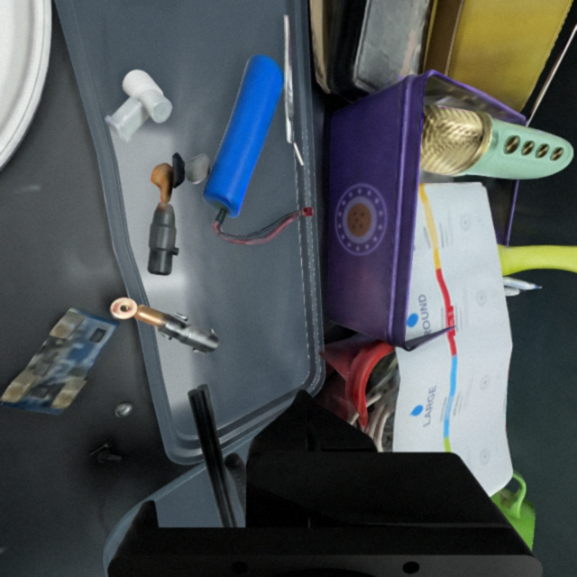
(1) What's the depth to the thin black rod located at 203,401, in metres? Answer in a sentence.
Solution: Measured from the camera, the thin black rod located at 203,401 is 0.126 m away.
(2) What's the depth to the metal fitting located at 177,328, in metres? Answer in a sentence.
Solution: Measured from the camera, the metal fitting located at 177,328 is 0.113 m away.
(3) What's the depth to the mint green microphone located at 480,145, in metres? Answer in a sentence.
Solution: Measured from the camera, the mint green microphone located at 480,145 is 0.146 m away.
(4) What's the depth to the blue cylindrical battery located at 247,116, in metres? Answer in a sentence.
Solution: Measured from the camera, the blue cylindrical battery located at 247,116 is 0.112 m away.
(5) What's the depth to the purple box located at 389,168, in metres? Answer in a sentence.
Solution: Measured from the camera, the purple box located at 389,168 is 0.130 m away.
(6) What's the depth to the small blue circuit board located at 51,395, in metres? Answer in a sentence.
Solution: Measured from the camera, the small blue circuit board located at 51,395 is 0.103 m away.
